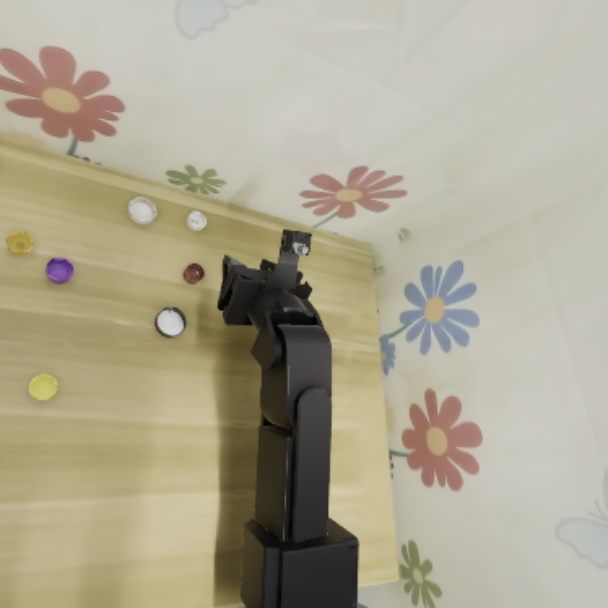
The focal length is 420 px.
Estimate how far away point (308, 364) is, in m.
0.440
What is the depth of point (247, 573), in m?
0.438
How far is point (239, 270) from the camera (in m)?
0.499
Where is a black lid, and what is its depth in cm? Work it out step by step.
Position in the image: (171, 322)
Edges: (154, 322), (186, 322)
Apparent span = 186 - 154 = 32 px
Real span ≈ 4.6 cm
Depth = focal length · real span / apparent span = 420 · 4.6 / 32 = 60.4 cm
